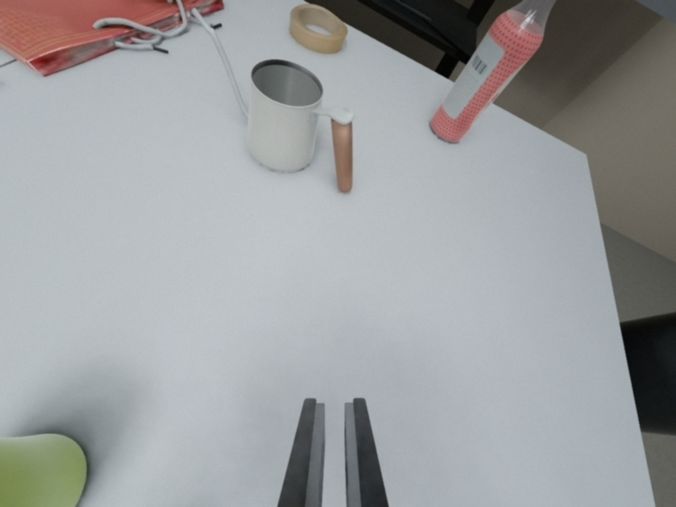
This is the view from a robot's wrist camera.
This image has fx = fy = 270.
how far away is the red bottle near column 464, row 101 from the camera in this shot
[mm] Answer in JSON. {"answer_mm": 387}
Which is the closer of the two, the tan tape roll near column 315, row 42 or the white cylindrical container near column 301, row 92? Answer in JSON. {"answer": "white cylindrical container"}
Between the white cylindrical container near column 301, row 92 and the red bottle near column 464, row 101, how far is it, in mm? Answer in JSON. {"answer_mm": 239}
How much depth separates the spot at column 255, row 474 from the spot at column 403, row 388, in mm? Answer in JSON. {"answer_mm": 55}
